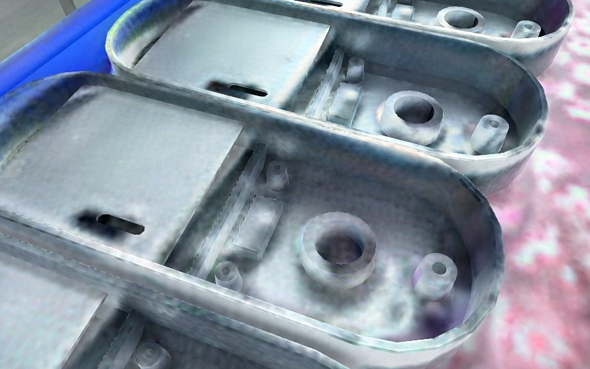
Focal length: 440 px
Seen from the camera, which is farther off, the casing at (379, 81) or point (167, 314)?
casing at (379, 81)
Give me the depth of point (577, 332). Answer in centimetres. Just the number.
12.9
what is distance of point (194, 226) to the camera
Answer in centimetres. Just the number.
15.0
Given point (35, 127) and point (507, 153), return the one farther from the camera.
point (35, 127)
Camera-to-point (343, 224) range? Answer in centimetres. Just the number.
14.2
the depth at point (360, 265)? Answer in centimetres. Just the number.
13.0
How far are point (194, 226) and the casing at (379, 81) from each other? Answer in centimetres. Just the number.
10.3
